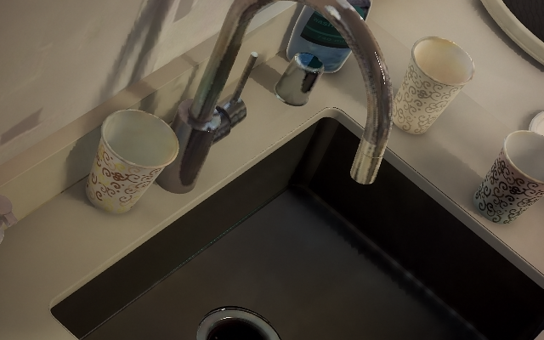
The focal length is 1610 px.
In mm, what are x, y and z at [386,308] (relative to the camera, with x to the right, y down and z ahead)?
(154, 187, 2165)

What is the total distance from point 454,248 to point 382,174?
13.7 centimetres

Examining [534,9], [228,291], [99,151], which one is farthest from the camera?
[534,9]

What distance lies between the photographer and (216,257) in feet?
6.988

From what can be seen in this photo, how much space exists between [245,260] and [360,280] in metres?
0.164

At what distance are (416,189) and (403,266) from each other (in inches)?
5.23

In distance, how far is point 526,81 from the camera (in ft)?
7.585

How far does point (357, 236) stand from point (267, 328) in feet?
0.727

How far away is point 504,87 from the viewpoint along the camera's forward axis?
2.288 meters

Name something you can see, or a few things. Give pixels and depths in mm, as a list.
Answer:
- metal faucet handle [233, 104]: 1974 mm
- chrome faucet spout [370, 59]: 1683 mm
- patterned paper cup [119, 152]: 1915 mm

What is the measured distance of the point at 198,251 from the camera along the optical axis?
6.967 ft

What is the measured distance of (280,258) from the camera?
2168mm

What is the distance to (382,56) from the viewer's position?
5.544ft

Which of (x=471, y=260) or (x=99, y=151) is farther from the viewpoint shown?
(x=471, y=260)

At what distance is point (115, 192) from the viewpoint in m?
1.867

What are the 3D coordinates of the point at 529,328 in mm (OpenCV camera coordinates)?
(340, 209, 2122)

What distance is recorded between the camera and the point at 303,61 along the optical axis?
2.092m
